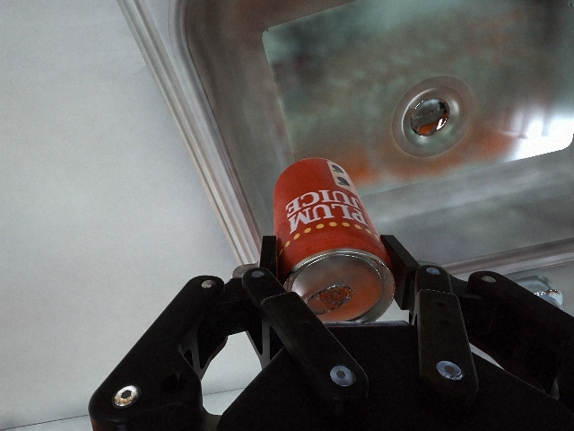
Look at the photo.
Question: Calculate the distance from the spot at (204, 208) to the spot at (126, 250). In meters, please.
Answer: approximately 0.097 metres

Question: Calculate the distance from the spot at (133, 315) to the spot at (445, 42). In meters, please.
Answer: approximately 0.449 metres

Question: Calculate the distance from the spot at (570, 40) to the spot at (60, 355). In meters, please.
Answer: approximately 0.681 metres

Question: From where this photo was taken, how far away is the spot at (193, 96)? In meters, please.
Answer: approximately 0.236 metres

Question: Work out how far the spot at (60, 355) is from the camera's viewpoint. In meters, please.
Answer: approximately 0.400 metres

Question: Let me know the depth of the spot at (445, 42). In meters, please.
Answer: approximately 0.321 metres

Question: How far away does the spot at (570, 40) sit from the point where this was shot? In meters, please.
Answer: approximately 0.321 metres

